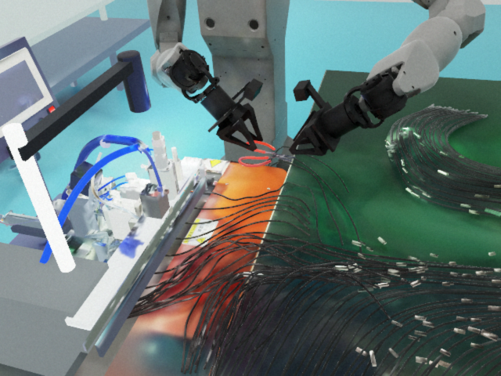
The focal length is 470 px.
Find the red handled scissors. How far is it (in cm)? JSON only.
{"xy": [282, 157], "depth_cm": 100.4}
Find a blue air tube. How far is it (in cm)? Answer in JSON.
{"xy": [100, 165], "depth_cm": 84.5}
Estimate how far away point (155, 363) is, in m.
0.716
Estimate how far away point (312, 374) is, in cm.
67.2
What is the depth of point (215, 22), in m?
1.226
